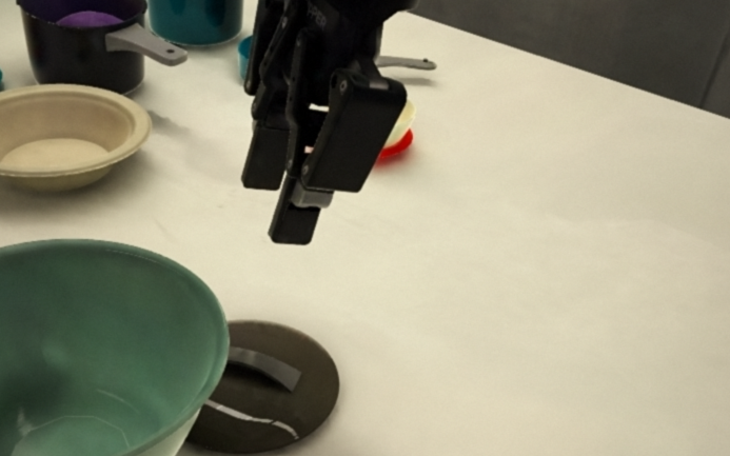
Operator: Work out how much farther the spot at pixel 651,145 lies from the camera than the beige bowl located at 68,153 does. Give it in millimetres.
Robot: 116 mm
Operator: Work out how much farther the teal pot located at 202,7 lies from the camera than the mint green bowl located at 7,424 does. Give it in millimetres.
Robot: 457 mm
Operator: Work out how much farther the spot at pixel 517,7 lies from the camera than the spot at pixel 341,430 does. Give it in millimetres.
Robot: 779 mm
